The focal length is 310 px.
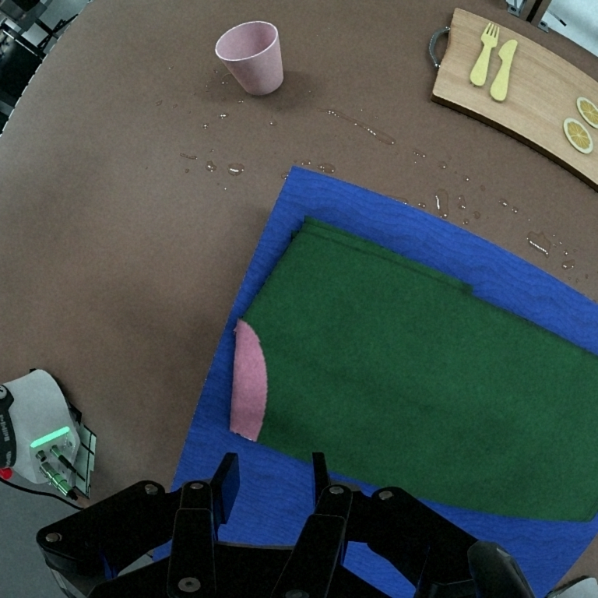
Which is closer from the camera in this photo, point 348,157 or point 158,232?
point 348,157

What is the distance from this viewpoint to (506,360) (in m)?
0.188

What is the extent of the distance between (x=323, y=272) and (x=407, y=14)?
0.481 meters

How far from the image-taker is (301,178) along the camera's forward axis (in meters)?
0.227

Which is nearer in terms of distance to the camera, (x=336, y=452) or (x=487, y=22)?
(x=336, y=452)

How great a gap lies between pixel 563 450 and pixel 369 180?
13.38 inches

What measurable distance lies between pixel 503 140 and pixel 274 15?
0.407m

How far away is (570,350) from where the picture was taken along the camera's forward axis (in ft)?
0.585

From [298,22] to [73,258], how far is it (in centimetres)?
51.5

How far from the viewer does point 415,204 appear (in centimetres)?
31.6

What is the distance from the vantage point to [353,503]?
0.098 meters

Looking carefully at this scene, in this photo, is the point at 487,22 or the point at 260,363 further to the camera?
the point at 487,22

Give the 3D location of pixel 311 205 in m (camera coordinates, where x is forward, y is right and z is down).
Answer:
(0.225, 0.010, -0.071)

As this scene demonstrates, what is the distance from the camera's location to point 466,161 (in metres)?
0.307

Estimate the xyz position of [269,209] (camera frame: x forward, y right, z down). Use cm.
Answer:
(34.2, -3.3, -10.3)

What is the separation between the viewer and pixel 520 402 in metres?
0.185

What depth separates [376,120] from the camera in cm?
32.6
